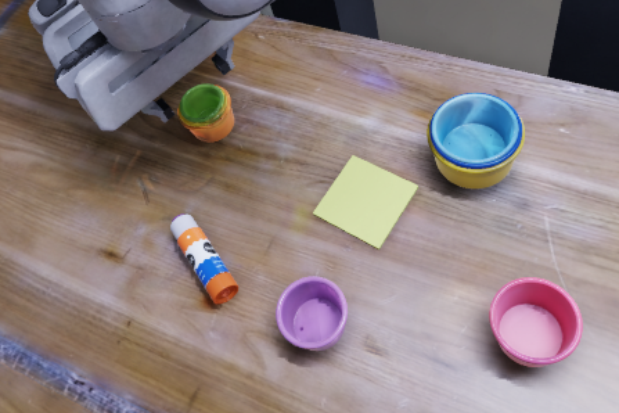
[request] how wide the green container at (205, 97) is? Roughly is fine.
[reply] About 2 inches
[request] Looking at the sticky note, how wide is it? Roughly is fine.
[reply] About 3 inches
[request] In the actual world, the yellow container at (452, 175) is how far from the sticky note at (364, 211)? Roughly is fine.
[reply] About 4 inches
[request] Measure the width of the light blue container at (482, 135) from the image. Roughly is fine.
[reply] About 3 inches
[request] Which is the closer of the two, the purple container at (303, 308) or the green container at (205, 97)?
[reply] The purple container
